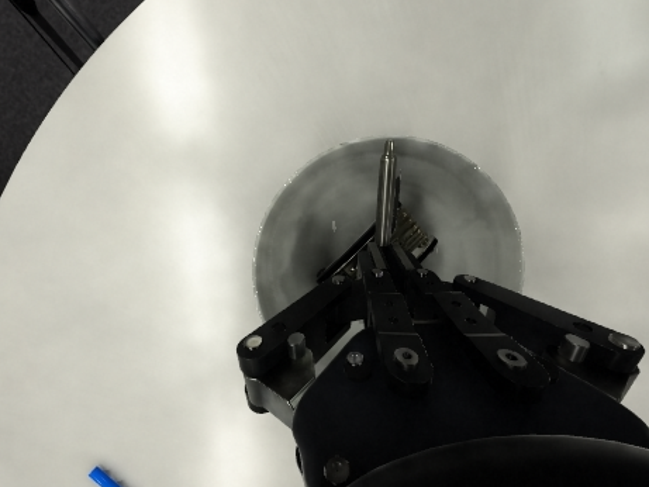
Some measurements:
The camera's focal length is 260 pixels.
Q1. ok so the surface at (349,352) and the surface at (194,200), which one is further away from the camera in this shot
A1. surface at (194,200)

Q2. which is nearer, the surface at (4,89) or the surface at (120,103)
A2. surface at (120,103)

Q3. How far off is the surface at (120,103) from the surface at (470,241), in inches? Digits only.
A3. 12

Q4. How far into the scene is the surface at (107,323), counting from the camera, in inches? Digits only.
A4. 9

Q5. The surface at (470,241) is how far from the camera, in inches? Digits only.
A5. 7

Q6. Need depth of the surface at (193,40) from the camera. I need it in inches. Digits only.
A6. 9

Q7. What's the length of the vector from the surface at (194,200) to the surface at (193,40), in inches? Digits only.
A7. 5

